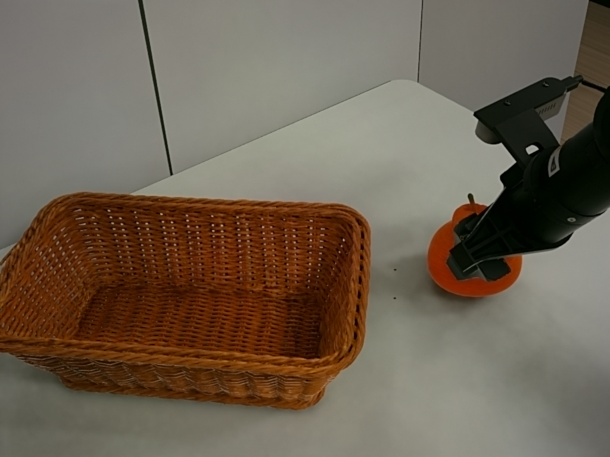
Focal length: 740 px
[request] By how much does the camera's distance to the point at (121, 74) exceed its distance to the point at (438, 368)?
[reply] The distance from the camera to the point at (121, 74) exceeds that to the point at (438, 368) by 5.1 inches.
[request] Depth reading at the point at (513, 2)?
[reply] The photo places the point at (513, 2) at a depth of 44.4 inches.
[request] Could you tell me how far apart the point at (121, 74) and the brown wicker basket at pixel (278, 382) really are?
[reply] The vector from the point at (121, 74) to the brown wicker basket at pixel (278, 382) has a length of 15.3 inches.
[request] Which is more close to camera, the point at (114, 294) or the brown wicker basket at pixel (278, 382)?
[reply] Of the point at (114, 294) and the brown wicker basket at pixel (278, 382), the lower depth value goes to the brown wicker basket at pixel (278, 382).
